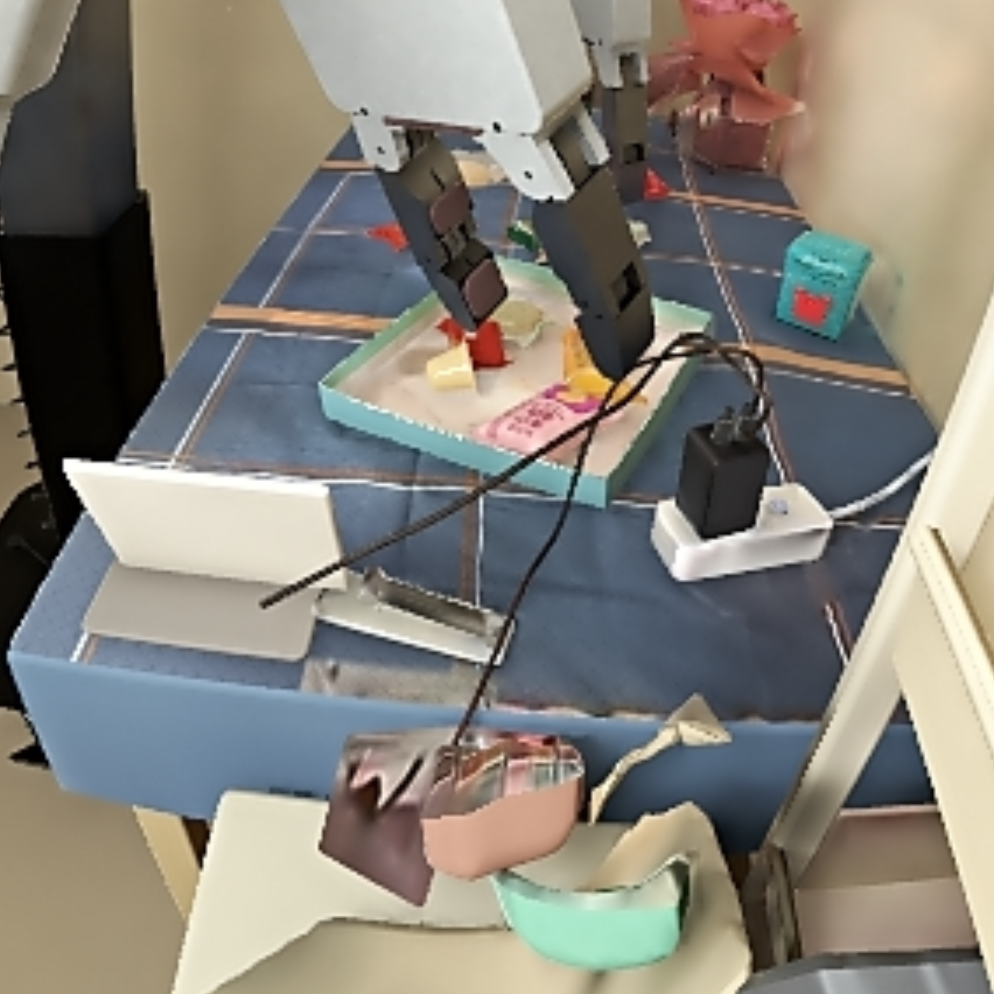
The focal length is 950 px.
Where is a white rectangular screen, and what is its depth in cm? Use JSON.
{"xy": [183, 582], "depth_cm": 52.9}
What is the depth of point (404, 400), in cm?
72.8
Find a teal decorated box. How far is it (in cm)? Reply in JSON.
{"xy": [817, 264], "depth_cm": 89.1}
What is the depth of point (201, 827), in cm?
65.4
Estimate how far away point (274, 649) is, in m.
0.501
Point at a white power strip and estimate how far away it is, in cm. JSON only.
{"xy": [792, 526], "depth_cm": 62.2}
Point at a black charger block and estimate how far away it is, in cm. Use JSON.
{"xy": [722, 481], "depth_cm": 56.8}
